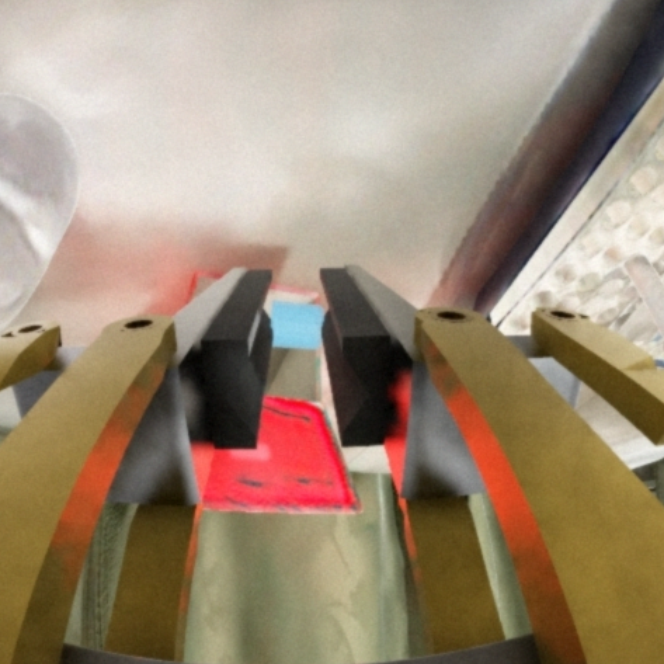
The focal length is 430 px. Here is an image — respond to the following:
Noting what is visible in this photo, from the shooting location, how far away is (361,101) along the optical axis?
0.369 ft

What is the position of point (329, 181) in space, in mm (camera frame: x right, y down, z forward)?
(-1, -50, 136)

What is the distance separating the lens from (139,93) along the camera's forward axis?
4.00 inches

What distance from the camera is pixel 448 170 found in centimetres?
13.4

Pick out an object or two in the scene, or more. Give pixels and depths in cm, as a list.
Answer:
- light blue cap (289, 333): 12.8 cm
- dark blue tray (621, 105): 9.6 cm

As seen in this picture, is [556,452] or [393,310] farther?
[393,310]

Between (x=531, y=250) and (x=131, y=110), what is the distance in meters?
0.139

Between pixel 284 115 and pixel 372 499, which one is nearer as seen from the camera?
pixel 284 115

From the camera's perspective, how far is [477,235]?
0.523 ft

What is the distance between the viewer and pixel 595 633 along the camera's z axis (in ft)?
0.038

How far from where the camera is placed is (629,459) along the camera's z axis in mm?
545

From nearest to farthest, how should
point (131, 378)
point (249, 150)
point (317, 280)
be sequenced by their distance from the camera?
point (131, 378), point (249, 150), point (317, 280)

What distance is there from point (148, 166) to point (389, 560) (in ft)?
1.458

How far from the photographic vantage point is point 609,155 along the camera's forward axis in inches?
4.52

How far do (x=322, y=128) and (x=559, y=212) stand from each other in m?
0.081

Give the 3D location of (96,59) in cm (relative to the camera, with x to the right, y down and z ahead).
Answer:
(-6.5, -7.8, 9.0)

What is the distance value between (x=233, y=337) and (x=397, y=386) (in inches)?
1.03

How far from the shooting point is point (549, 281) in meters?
0.150
